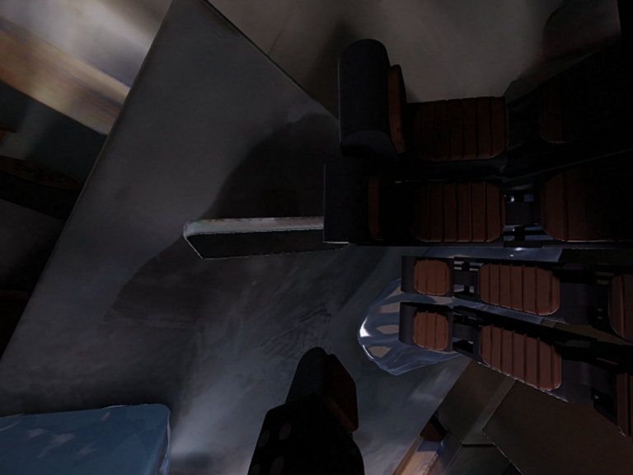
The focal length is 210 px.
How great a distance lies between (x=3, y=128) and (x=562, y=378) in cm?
96.5

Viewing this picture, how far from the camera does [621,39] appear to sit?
44 mm

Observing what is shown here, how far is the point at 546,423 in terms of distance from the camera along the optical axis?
1.219 ft

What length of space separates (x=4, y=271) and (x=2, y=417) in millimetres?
345

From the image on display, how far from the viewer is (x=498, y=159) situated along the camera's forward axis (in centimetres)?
6.3

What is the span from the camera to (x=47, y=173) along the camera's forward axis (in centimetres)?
50.4

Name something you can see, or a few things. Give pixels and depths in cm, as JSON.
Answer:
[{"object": "phone", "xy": [290, 233], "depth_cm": 16.6}]

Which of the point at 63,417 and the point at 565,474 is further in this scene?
the point at 565,474

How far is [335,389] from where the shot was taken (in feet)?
0.231

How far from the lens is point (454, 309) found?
109 mm

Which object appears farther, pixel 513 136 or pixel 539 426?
pixel 539 426

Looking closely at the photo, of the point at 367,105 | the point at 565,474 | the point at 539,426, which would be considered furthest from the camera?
the point at 539,426

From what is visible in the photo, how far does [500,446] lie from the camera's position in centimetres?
40.1

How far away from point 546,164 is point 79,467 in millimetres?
331

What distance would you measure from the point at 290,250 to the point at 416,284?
0.130 meters

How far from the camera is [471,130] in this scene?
0.201 feet

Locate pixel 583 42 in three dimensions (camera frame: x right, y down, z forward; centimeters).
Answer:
(107.8, -78.8, 85.3)

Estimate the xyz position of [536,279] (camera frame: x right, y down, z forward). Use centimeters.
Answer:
(8.2, 1.6, 7.8)
